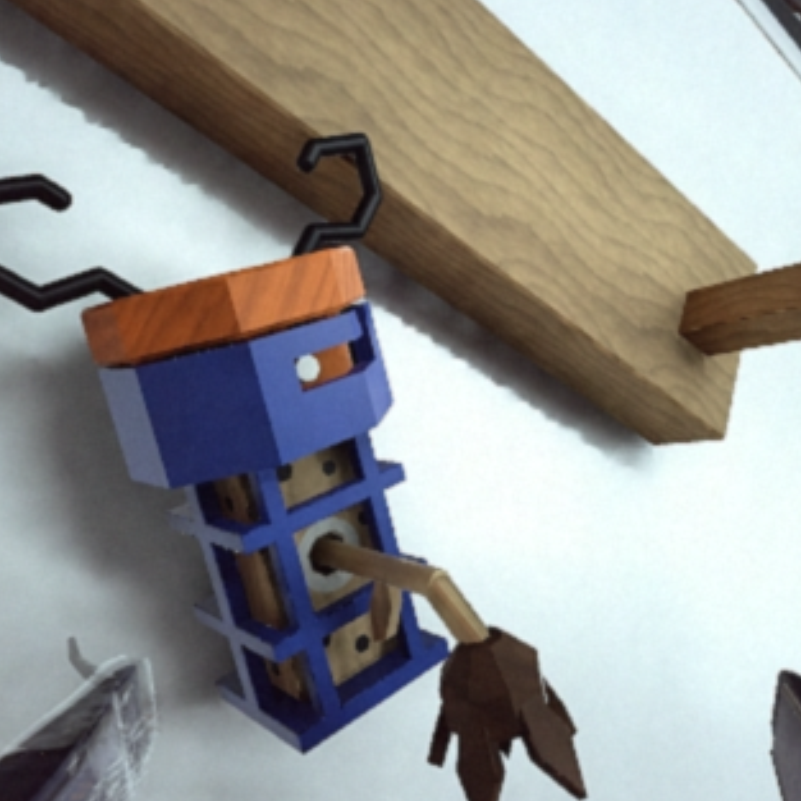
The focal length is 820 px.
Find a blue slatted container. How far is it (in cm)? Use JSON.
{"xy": [231, 426], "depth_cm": 14.7}
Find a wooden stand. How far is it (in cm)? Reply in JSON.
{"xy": [280, 37], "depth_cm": 18.6}
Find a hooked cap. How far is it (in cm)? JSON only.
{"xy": [147, 313], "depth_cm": 14.5}
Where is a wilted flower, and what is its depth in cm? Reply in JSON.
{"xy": [492, 682], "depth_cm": 13.2}
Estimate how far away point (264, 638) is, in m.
0.16
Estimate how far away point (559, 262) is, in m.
0.23
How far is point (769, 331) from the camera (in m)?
0.24
